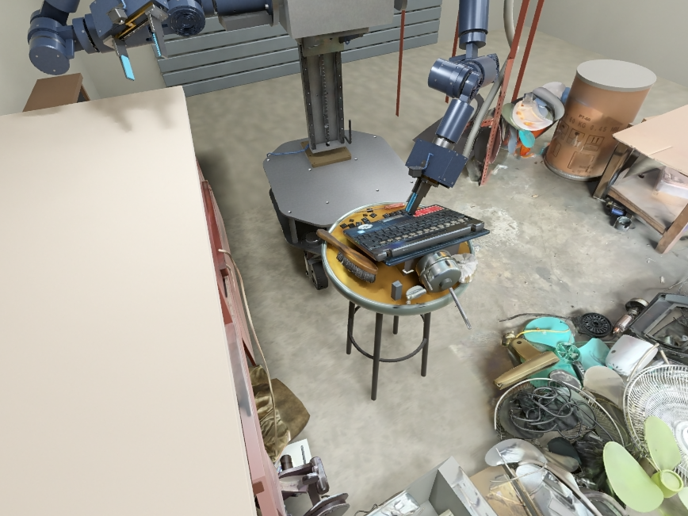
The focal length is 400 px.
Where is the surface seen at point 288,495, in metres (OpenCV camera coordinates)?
(-0.128, 0.548, 0.897)

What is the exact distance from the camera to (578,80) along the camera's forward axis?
6.359 ft

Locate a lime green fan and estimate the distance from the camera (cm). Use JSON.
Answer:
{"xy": [635, 490], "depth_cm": 98.8}

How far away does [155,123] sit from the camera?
1004 millimetres

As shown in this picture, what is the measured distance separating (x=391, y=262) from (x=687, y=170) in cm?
131.6

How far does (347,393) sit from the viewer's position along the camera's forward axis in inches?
53.47

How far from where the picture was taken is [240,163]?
2.42 meters

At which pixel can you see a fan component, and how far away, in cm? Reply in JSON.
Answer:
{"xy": [559, 448], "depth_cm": 115.1}

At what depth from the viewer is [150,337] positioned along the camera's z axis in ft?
1.81

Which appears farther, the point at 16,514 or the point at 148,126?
the point at 148,126

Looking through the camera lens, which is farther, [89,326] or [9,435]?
[89,326]

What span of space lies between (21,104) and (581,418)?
240.1cm

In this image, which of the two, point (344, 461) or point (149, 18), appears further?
point (344, 461)

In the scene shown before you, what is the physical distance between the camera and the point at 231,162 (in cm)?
243.1

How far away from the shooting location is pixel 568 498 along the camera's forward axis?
0.99 m

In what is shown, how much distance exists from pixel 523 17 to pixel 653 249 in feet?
3.79

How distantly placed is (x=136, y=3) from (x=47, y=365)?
714 millimetres

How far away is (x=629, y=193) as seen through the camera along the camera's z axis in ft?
6.18

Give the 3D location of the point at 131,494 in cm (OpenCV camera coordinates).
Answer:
(-22.4, 25.0, 41.2)
